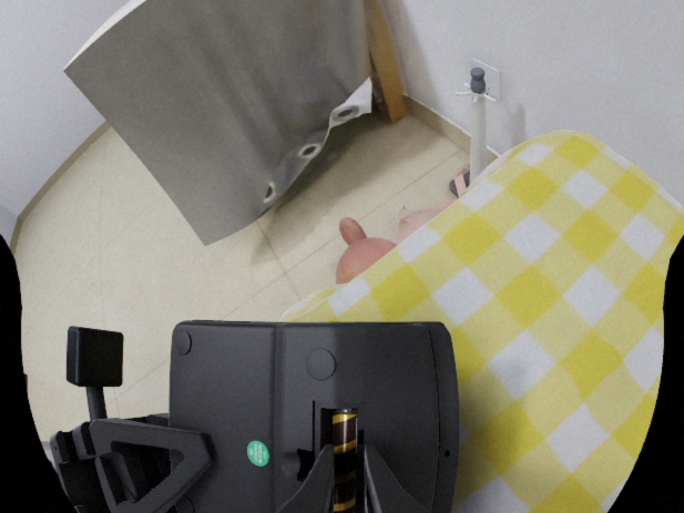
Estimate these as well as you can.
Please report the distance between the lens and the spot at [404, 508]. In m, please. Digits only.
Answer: 0.070
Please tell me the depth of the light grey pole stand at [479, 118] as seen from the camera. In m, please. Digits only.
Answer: 0.687
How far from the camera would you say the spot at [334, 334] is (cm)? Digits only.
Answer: 12.5
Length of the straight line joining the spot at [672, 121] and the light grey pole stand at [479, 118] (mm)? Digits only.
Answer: 421
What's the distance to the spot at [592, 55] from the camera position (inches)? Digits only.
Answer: 16.0
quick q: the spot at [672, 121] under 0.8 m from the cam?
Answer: Yes
